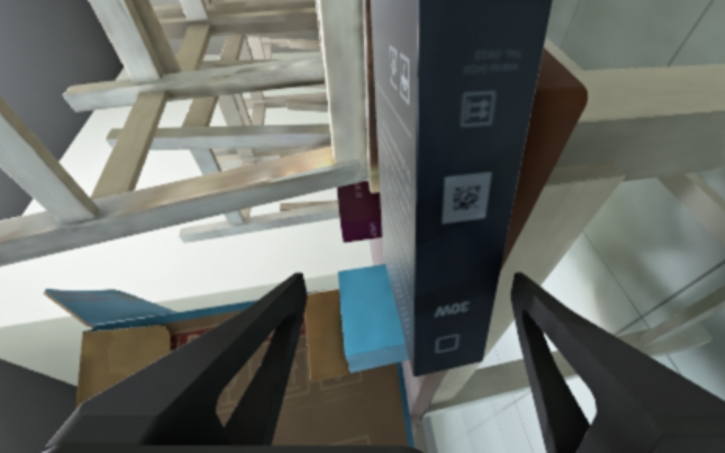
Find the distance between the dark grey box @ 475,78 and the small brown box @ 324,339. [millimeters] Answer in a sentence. From the dark grey box @ 475,78 to the small brown box @ 324,339 it is 310 millimeters.
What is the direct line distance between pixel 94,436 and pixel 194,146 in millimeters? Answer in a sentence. The segment joining pixel 94,436 and pixel 194,146 has a length of 795 millimeters.
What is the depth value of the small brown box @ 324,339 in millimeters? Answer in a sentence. The small brown box @ 324,339 lies at roughly 349 millimeters from the camera.
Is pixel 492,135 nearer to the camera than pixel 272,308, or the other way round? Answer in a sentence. Of pixel 272,308 and pixel 492,135, nearest the camera position is pixel 492,135.
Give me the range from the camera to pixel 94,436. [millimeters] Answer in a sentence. The estimated depth of pixel 94,436 from the camera is 74 millimeters.
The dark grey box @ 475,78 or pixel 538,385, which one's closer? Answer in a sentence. In the comparison between pixel 538,385 and the dark grey box @ 475,78, the closer to the camera is the dark grey box @ 475,78.
